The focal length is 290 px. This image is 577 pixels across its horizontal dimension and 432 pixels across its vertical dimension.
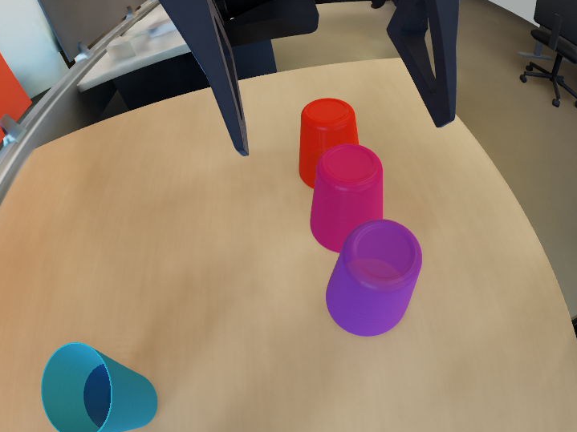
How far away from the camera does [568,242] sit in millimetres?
932

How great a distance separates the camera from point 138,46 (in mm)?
823

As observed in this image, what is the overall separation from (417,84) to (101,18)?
1.49m

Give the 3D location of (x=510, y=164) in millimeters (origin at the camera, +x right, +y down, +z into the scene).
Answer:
(1219, -257, 1240)

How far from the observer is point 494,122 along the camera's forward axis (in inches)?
56.91

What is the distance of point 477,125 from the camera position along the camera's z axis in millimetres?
1441

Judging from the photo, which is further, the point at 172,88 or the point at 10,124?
the point at 172,88

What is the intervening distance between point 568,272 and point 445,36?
4.799ft

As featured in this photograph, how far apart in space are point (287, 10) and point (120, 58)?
950 millimetres

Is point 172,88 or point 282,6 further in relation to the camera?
point 172,88

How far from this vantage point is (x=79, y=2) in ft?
2.42

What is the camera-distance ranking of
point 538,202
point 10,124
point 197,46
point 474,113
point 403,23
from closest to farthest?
1. point 197,46
2. point 403,23
3. point 10,124
4. point 538,202
5. point 474,113

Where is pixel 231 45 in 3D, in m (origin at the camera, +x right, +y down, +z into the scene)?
(-0.031, -0.100, 0.146)

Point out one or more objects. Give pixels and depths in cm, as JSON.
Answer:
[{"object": "pink plastic cup", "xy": [352, 190], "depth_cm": 21.9}, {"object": "blue plastic cup", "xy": [93, 381], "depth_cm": 18.3}, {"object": "purple plastic cup", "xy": [389, 268], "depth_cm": 17.5}]

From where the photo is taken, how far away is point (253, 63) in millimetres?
1042

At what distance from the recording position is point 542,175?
46.05 inches

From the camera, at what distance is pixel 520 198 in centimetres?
111.6

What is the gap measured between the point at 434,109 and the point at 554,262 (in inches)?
55.13
